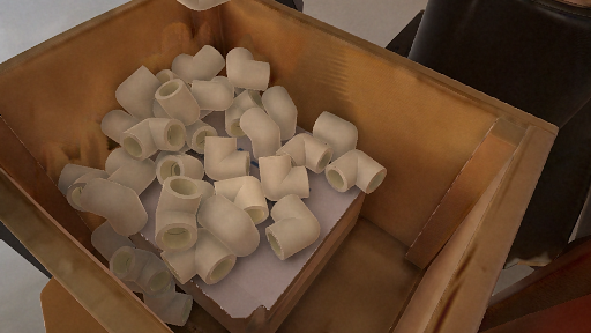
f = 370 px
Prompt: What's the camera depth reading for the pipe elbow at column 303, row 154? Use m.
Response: approximately 0.402 m

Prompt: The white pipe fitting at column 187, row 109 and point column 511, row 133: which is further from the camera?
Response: the white pipe fitting at column 187, row 109

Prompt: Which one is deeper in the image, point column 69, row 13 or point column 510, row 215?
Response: point column 69, row 13

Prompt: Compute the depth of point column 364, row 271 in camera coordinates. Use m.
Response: approximately 0.475 m

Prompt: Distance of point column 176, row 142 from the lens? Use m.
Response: approximately 0.395 m

